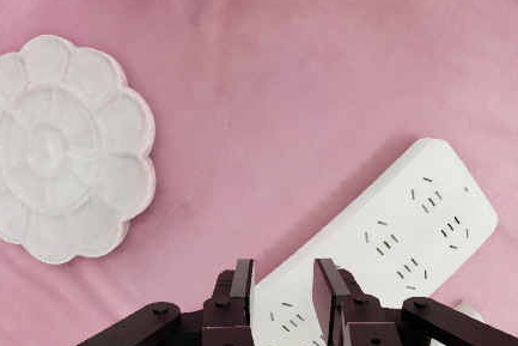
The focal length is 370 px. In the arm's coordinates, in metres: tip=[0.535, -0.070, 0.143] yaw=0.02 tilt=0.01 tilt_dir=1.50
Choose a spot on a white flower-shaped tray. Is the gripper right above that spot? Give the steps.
White flower-shaped tray: at (47, 153)
Going straight down, the gripper lands at: (274, 215)
Error right in the picture ≈ -0.170 m
Error up in the picture ≈ 0.044 m
Picture right, in the arm's axes = (cos(yaw), sin(yaw)) = (cos(0.02), sin(0.02)) = (1.000, 0.020)
Picture up, in the arm's axes = (-sin(yaw), cos(yaw)) = (-0.020, 1.000)
Move = error right × picture right + error up × picture up = -0.170 × (1.000, 0.020) + 0.044 × (-0.020, 1.000) = (-0.171, 0.041) m
Target = tip + move = (0.535, -0.070) + (-0.171, 0.041) = (0.364, -0.029) m
Distance to move = √((-0.171)² + 0.041²) = 0.176 m
Lined up (within 0.02 m)? 0.176 ≥ 0.02, so no
